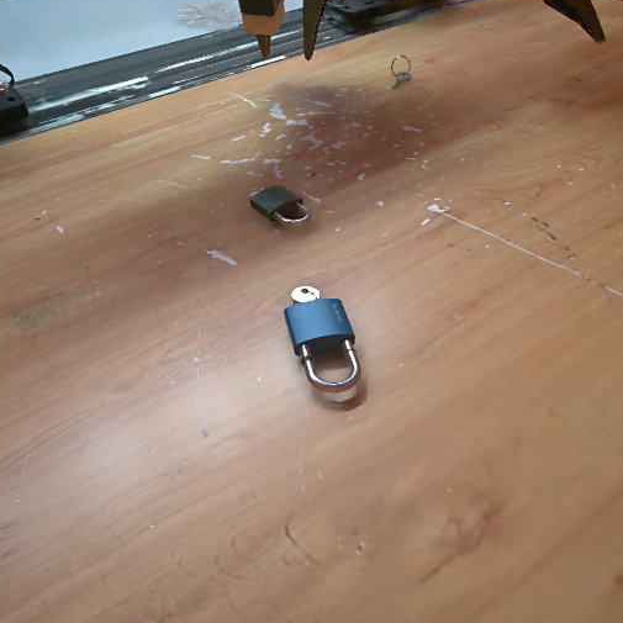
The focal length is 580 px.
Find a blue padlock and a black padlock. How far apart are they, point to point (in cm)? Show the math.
Blue padlock: at (327, 316), depth ≈ 35.4 cm
Black padlock: at (272, 198), depth ≈ 45.3 cm
Difference across the image ≈ 11.0 cm
Depth difference = 45.3 - 35.4 = 9.9 cm
Straight-line distance = sqrt(difference across the image^2 + depth difference^2) = sqrt(11.0^2 + 9.9^2) = 14.8 cm
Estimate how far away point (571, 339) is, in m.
0.356
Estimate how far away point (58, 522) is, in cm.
28.4
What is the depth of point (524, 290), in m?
0.389
